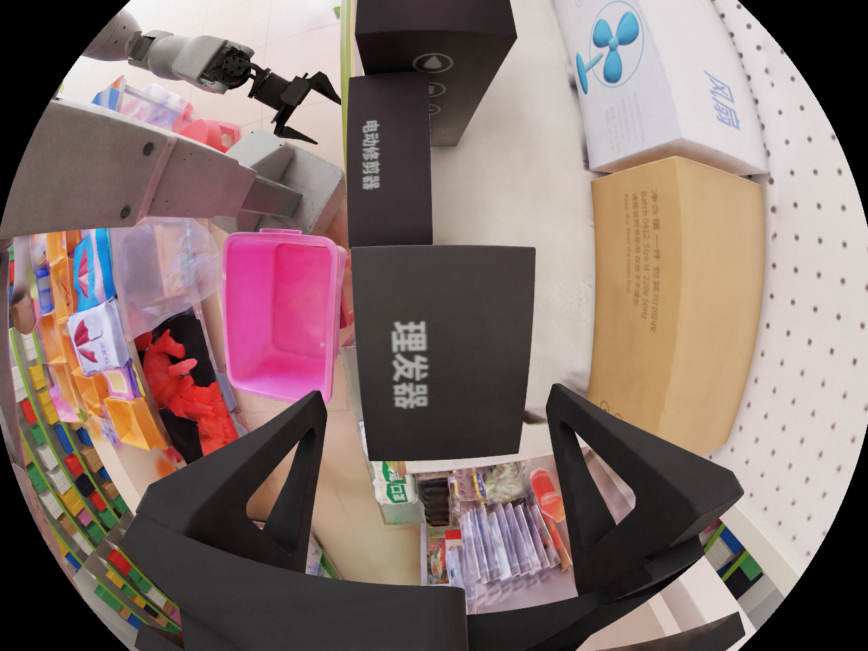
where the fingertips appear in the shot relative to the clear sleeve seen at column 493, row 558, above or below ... above
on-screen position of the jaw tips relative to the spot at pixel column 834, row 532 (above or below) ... above
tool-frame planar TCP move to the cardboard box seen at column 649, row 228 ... right: 6.4 inches, up: 2.1 inches
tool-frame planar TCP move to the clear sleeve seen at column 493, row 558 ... right: 3.2 inches, down: 14.0 inches
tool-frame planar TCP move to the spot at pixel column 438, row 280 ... right: 0.0 inches, up: 1.8 inches
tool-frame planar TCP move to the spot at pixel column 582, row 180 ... right: 5.8 inches, up: 3.0 inches
